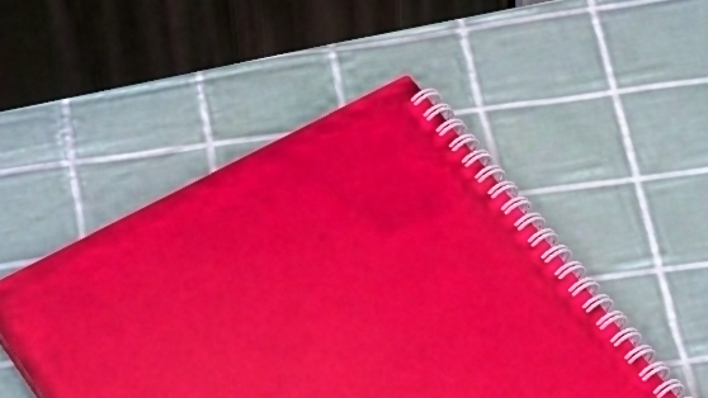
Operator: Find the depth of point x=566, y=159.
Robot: 102.9 centimetres
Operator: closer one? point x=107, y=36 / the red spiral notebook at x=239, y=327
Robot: the red spiral notebook at x=239, y=327
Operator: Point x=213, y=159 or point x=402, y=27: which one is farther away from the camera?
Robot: point x=402, y=27
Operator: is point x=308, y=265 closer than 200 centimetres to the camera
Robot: yes
